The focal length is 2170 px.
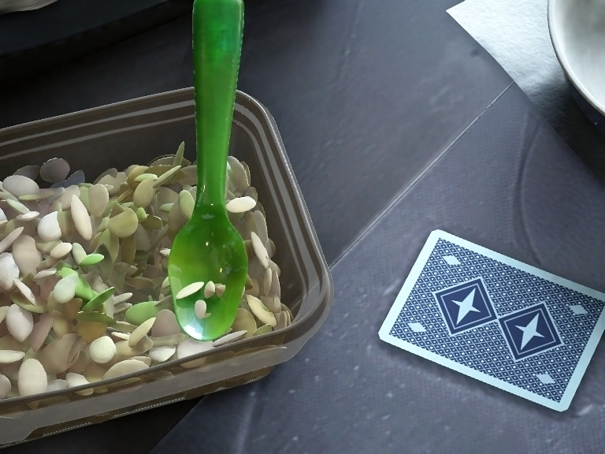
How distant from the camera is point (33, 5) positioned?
3.281 ft

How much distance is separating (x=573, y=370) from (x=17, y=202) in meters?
0.248

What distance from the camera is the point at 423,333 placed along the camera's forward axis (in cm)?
94.1

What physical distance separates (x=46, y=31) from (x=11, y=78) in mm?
31

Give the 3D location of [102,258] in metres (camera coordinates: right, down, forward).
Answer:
(-0.083, 0.013, 0.903)

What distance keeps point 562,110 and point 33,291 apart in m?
0.265

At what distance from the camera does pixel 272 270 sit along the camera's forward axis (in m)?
0.921

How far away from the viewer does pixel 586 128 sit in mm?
999

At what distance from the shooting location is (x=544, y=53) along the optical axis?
102.3cm

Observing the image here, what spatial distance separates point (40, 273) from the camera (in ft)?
2.965

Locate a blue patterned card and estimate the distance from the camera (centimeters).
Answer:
[556, 340], 93.8 centimeters

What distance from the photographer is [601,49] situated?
101.6 centimetres

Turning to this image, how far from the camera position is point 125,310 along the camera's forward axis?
2.995ft

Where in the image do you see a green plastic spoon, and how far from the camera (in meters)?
(221, 257), 0.910 meters

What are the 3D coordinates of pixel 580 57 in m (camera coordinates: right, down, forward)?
(0.129, -0.079, 1.009)

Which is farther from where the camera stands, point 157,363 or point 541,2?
point 541,2

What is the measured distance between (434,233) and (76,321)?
0.171 metres

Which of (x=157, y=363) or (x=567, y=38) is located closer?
(x=157, y=363)

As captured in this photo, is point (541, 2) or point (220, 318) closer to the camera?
point (220, 318)
